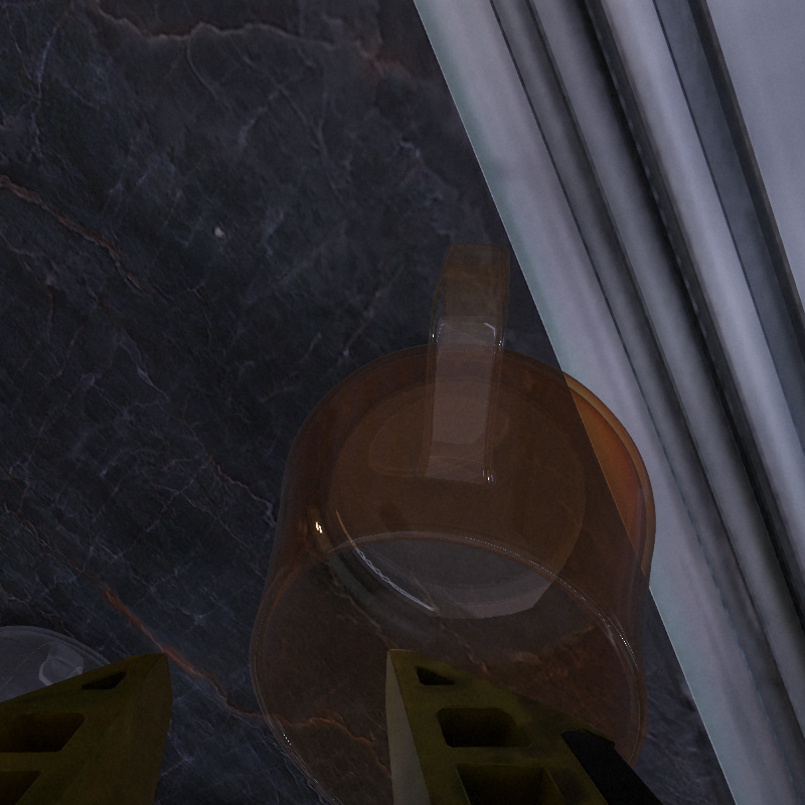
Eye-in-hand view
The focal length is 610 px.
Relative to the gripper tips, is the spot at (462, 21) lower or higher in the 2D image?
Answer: Higher.
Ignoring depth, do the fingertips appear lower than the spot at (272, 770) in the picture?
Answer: No.
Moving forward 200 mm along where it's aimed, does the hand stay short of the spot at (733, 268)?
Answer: No.
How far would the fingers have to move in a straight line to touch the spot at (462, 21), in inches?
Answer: 6.6 in.
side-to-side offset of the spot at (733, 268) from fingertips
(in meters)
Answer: Right by 0.111 m.
